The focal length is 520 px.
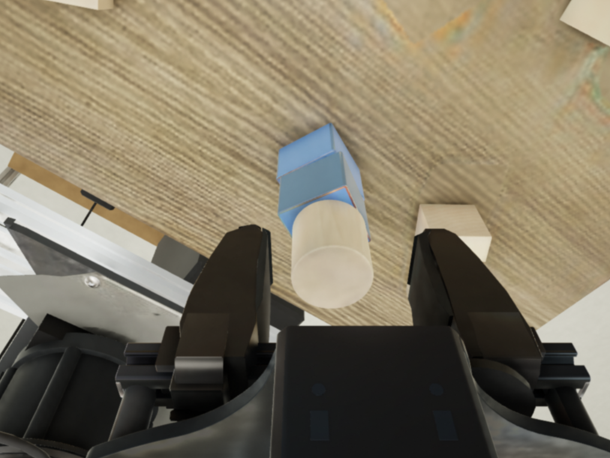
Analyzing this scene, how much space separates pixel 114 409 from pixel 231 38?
20.0cm

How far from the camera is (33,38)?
0.222m

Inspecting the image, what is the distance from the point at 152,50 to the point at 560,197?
0.212 meters

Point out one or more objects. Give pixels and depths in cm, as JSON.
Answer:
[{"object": "blue block", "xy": [293, 185], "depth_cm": 21.5}, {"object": "blue wooden cube", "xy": [300, 151], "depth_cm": 23.6}, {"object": "cylinder", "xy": [335, 250], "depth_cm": 17.6}]

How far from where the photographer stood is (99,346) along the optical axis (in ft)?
0.969

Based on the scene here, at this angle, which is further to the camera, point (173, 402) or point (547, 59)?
point (547, 59)

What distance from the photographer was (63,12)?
0.216 metres

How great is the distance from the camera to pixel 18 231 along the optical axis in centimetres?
26.8

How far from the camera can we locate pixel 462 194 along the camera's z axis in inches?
10.53

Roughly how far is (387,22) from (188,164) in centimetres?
11.5

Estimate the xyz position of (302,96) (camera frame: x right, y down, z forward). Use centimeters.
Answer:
(-0.1, -6.0, 23.7)

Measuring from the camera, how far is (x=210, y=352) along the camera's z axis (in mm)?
104

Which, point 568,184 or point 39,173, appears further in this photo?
point 39,173

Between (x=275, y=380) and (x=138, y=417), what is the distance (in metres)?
0.046

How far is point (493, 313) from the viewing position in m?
0.112

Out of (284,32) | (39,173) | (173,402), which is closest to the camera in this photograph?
(173,402)

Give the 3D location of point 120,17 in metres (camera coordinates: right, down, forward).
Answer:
(-0.078, -0.089, 0.217)

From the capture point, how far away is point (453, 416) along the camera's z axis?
0.067 metres
